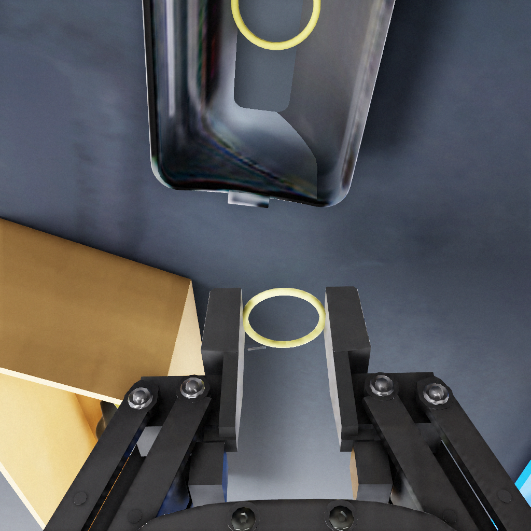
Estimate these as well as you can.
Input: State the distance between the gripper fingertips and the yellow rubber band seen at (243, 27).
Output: About 6.7 cm.
